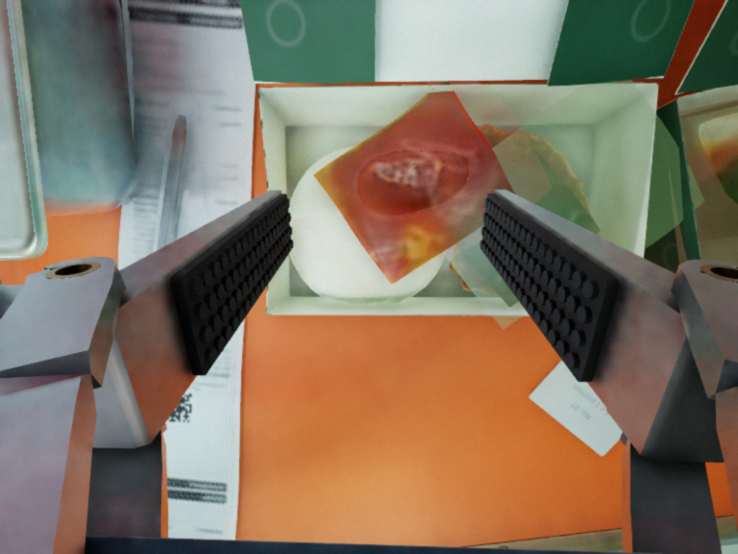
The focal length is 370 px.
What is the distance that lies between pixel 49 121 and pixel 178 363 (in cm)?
15.2

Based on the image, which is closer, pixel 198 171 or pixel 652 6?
pixel 652 6

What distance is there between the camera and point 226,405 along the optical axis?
0.235 metres

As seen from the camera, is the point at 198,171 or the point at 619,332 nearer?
the point at 619,332

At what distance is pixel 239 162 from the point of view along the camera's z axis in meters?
0.217

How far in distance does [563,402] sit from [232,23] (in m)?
0.295

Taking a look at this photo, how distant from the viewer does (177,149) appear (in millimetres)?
210

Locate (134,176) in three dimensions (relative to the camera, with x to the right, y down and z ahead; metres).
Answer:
(-0.135, -0.058, 0.213)

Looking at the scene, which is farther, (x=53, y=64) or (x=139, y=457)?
(x=53, y=64)

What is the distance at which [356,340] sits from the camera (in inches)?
9.08

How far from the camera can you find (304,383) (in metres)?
0.235

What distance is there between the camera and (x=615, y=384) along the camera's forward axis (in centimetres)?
5.9

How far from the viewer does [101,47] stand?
18.5cm

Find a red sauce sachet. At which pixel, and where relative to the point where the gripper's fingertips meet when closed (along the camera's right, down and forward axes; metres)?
(415, 189), offset (0.015, -0.019, 0.037)

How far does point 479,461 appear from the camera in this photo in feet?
0.780

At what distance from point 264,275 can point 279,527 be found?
0.736ft

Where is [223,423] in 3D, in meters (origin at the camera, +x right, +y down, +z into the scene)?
(-0.093, 0.093, 0.236)

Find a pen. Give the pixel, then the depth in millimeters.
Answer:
(165, 221), 215 millimeters
